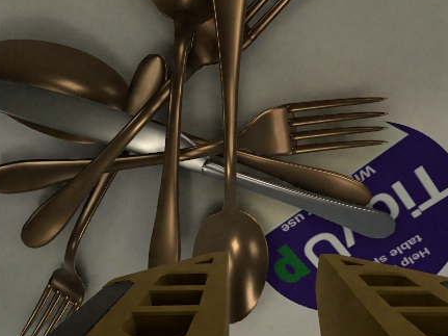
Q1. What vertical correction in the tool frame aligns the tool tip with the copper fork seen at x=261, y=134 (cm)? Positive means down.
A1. -1.4

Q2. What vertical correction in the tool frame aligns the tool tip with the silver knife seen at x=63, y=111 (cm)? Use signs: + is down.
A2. -2.8

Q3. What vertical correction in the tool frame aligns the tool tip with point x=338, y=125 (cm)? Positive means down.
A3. -1.8

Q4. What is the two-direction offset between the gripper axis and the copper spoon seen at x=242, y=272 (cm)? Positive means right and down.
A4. (-0.8, 6.9)

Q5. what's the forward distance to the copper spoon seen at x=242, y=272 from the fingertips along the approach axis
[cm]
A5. 9.2

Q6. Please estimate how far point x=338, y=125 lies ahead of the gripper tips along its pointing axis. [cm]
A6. 9.9

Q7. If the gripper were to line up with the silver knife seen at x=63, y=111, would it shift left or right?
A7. left

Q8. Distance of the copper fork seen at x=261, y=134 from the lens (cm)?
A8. 18.7

